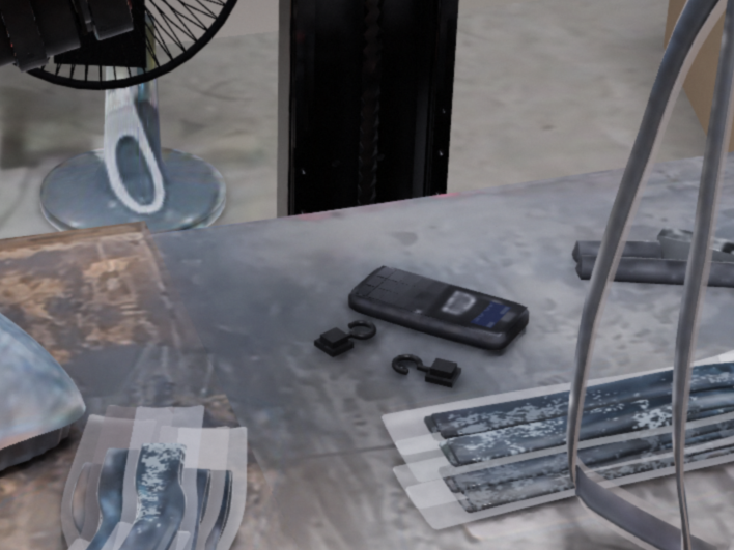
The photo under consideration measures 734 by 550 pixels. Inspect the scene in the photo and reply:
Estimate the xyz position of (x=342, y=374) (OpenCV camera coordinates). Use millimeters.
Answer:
(-15, 63, 1187)

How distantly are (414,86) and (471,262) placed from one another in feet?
1.02

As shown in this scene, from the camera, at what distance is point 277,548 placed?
104.4 centimetres

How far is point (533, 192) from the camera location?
4.568ft

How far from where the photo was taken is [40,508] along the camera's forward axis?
106.5cm

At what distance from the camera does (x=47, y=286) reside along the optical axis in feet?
4.12

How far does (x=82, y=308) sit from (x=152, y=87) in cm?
161.3

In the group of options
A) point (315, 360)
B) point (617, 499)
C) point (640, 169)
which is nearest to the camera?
point (640, 169)

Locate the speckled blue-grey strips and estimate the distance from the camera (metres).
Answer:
[540,437], 1.117 metres

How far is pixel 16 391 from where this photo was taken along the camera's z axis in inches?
42.00

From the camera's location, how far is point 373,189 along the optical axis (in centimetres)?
158.1

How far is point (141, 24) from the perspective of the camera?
269.5 centimetres

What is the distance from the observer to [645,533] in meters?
1.02

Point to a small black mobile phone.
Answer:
(400, 290)

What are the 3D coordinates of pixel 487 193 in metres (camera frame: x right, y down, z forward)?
(0.089, -0.060, 1.388)

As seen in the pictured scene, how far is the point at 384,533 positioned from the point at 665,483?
174mm

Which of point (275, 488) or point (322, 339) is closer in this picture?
point (275, 488)

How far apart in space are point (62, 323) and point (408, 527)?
29.2cm

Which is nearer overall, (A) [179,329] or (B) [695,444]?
(B) [695,444]
